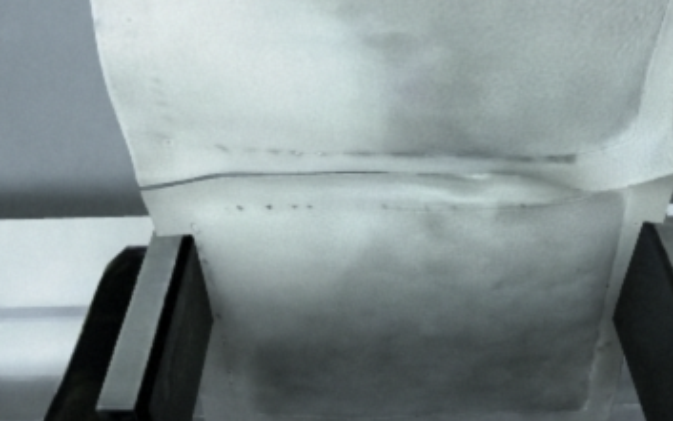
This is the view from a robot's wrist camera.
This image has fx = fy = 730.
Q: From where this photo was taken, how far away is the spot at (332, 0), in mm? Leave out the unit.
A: 80
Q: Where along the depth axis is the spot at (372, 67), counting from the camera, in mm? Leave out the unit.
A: 85
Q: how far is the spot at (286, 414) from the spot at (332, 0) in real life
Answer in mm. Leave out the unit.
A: 87
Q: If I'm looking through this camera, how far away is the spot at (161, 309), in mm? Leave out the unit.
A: 101
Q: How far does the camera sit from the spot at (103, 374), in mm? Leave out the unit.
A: 99
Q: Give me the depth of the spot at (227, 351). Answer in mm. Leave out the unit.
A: 132
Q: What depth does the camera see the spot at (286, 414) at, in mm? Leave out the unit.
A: 141
